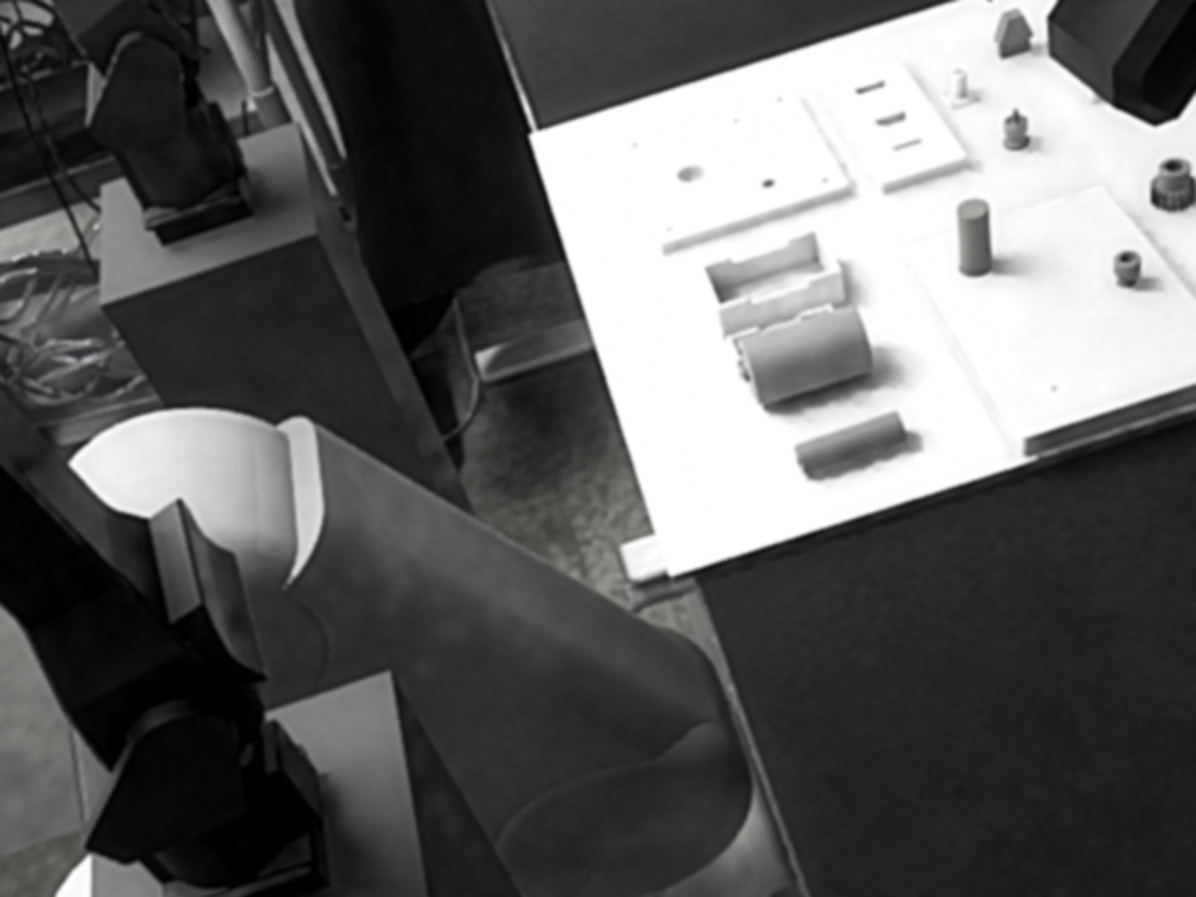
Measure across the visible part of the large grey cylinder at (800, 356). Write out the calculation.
Physical span ≈ 6.2 cm
Edges: (742, 375), (867, 335)
Apparent span = √((867 - 742)² + (375 - 335)²) = 131 px
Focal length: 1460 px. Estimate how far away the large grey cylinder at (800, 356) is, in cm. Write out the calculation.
Distance from the camera = focal length × physical span / apparent span = 1460 × 6.2 / 131 = 69.1 cm
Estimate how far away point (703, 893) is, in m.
1.175
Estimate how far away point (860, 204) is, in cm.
79.5
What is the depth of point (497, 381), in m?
1.938
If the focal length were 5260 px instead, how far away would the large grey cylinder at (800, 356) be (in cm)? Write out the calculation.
Distance from the camera = focal length × physical span / apparent span = 5260 × 6.2 / 131 = 248.9 cm
